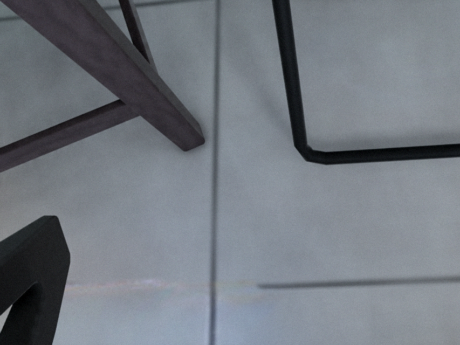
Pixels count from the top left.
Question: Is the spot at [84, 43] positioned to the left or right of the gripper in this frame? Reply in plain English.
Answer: The spot at [84, 43] is positioned to the gripper's left.

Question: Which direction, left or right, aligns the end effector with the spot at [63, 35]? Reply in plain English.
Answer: To grasp the spot at [63, 35], the jaws have to slide left.

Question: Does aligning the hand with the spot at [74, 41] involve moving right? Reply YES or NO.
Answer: NO

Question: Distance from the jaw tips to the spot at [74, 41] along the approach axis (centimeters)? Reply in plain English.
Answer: Along where the gripper points, the separation between its tips and the spot at [74, 41] is 38 centimeters.

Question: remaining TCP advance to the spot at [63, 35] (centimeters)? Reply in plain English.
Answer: Along the gripper's pointing direction, the spot at [63, 35] lies ahead of the fingertips by 37 centimeters.

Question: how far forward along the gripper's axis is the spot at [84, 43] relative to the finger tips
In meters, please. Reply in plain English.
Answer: Along the tool axis, the spot at [84, 43] sits beyond the tool tip by 0.38 meters.

